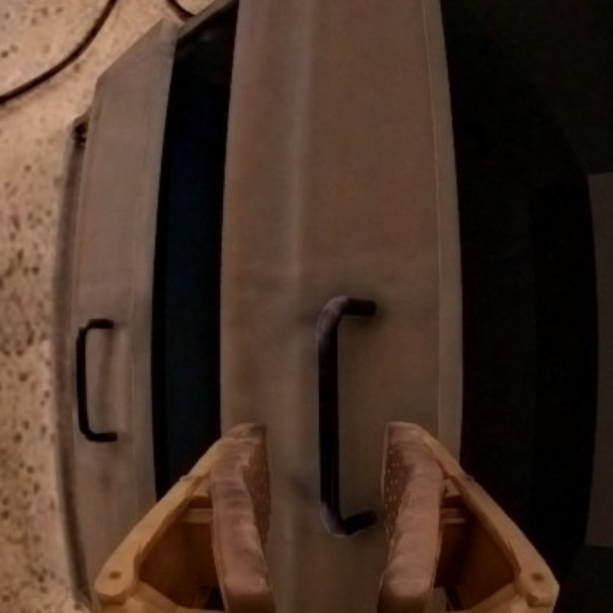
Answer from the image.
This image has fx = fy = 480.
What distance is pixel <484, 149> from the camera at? 52.8 centimetres.
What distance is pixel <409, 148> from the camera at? 19.7 centimetres.
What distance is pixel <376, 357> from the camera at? 20.1 centimetres.
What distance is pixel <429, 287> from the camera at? 18.6 centimetres.
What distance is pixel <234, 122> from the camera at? 28.1 centimetres.
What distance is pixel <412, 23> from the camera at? 19.8 centimetres.
